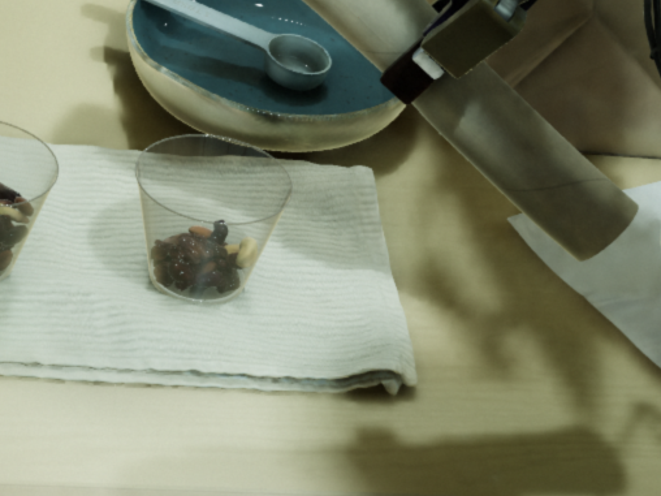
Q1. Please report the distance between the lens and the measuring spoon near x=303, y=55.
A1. 2.42 m

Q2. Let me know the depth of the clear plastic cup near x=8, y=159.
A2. 2.20 m

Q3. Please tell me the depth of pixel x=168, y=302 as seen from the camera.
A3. 2.19 m

